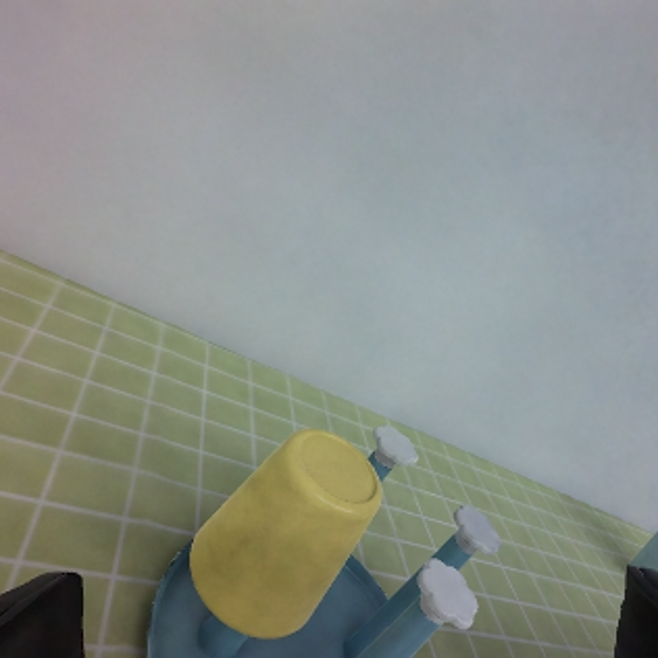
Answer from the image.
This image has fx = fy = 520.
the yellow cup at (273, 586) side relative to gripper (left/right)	left
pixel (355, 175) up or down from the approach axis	up
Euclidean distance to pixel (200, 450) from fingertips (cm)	34.5
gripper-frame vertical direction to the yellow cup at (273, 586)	down
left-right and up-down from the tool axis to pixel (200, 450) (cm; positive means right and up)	[-14.2, -8.5]
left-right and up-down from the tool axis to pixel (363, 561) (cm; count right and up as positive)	[-1.3, -17.9]
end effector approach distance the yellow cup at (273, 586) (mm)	131
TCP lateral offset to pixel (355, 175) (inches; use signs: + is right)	-0.9
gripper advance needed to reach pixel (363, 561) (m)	0.301
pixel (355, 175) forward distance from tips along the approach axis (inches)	16.6
